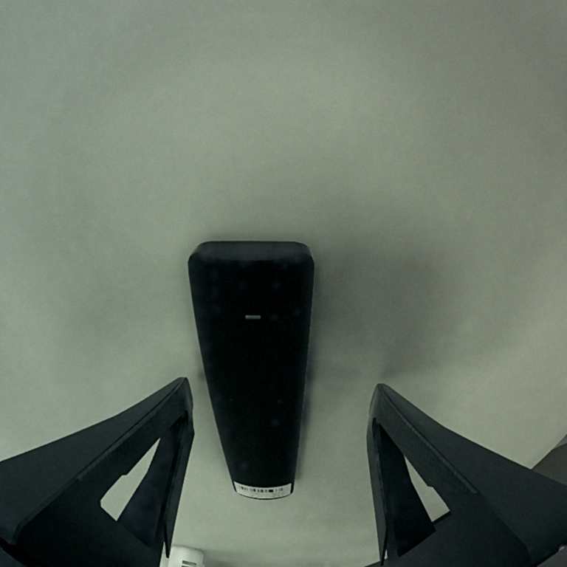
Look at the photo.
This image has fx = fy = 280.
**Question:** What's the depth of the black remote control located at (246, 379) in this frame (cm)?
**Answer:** 8.7 centimetres.

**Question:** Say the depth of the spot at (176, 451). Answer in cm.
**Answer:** 7.7 centimetres.

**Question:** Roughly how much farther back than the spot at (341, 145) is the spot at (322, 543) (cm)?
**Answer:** 16.5 centimetres.

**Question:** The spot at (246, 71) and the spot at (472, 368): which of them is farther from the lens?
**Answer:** The spot at (472, 368).

